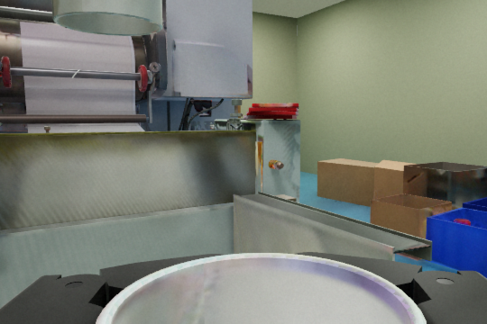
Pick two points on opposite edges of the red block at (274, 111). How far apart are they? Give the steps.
Physical span ≈ 7.8 cm
Endpoints: (248, 111), (298, 111)
Span in the image = 298 - 248 = 50 px
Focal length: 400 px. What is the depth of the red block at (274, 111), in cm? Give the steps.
Distance = focal length · physical span / span in the image = 400 · 7.8 / 50 = 62.4 cm
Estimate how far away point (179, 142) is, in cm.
57.4
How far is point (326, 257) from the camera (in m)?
0.175
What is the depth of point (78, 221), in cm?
50.9
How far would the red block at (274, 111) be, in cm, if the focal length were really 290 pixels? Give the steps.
Distance = focal length · physical span / span in the image = 290 · 7.8 / 50 = 45.2 cm
